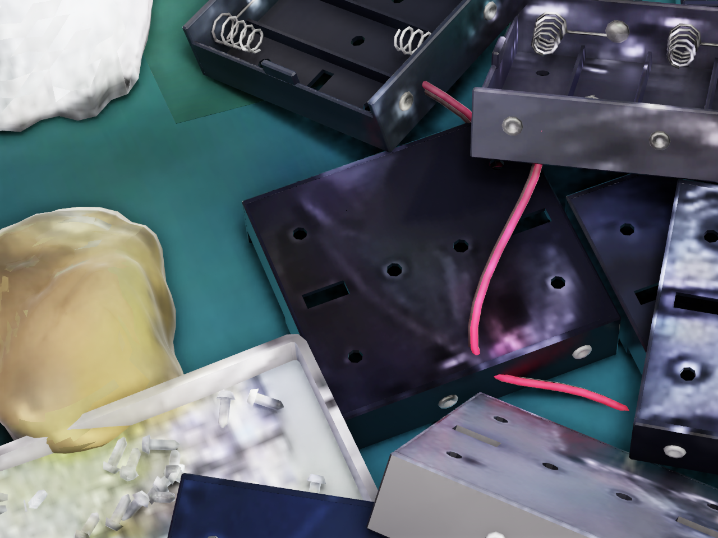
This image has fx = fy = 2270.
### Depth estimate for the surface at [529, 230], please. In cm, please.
47.9 cm

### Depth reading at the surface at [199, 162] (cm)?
51.1 cm

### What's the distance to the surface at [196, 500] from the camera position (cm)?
42.1 cm

